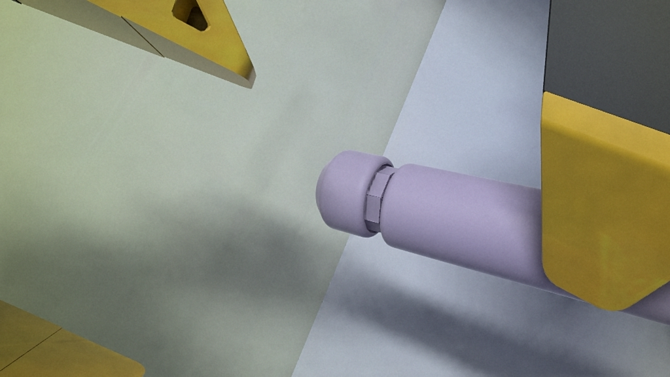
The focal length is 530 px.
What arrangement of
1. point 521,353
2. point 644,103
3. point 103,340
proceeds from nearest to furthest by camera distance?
point 644,103 → point 521,353 → point 103,340

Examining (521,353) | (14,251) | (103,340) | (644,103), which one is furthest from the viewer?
(14,251)

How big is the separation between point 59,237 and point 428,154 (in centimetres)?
19.3

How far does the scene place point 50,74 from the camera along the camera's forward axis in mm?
308

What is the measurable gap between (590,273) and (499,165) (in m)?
0.16

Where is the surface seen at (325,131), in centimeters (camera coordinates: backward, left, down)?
(-27.4, 0.5, -3.0)

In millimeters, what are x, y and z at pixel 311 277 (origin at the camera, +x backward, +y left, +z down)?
(-249, 11, 42)

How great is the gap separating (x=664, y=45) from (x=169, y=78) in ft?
0.87

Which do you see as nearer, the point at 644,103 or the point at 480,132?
the point at 644,103

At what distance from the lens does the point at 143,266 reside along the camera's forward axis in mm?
261

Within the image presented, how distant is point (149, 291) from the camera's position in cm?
25.6

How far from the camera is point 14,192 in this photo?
0.28m

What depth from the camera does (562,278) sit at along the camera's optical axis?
3.94 inches

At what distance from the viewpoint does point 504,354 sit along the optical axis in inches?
8.86

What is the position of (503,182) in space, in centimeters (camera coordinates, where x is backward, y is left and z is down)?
(-11.9, -3.8, -0.1)

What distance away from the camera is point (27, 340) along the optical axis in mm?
98

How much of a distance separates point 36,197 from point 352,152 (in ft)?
0.72

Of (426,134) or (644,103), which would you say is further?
(426,134)

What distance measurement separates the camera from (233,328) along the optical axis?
24.5cm

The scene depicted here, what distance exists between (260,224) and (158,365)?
8.0 centimetres

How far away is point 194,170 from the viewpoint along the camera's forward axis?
10.85 inches

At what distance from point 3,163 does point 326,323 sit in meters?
0.20

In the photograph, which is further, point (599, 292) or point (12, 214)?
point (12, 214)
